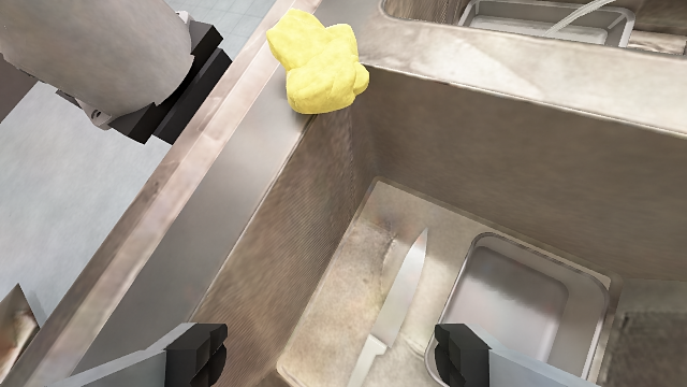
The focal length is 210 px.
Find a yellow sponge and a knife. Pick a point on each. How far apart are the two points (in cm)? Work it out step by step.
Yellow sponge: at (312, 68), depth ~ 17.9 cm
Knife: at (403, 282), depth ~ 40.6 cm
Offset in the image plane ~ 30.5 cm
Depth offset = 40.6 - 17.9 = 22.7 cm
Straight-line distance = sqrt(offset in the image plane**2 + depth offset**2) = sqrt(30.5**2 + 22.7**2) = 38.0 cm
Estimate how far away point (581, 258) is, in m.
0.358
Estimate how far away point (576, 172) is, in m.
0.204
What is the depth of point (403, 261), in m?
0.427
